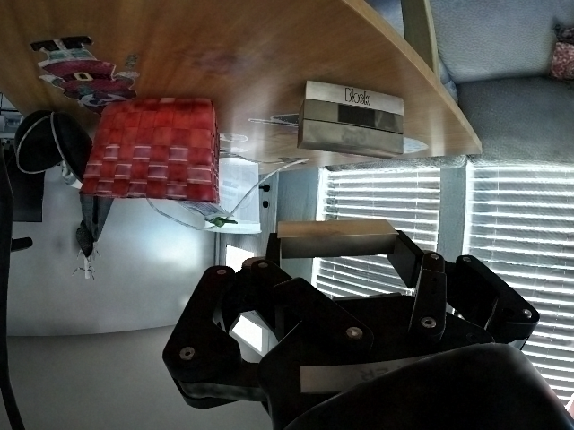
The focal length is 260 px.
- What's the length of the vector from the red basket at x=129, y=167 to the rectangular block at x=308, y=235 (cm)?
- 15.5cm
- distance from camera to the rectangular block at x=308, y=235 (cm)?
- 15.0cm
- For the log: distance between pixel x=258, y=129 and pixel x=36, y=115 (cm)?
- 24.8cm
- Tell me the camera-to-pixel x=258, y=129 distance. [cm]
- 28.5cm
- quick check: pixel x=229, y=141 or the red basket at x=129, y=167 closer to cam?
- the red basket at x=129, y=167
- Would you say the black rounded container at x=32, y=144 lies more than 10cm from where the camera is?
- yes
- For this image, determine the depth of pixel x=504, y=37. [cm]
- 46.7cm
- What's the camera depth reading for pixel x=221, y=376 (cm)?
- 6.6cm
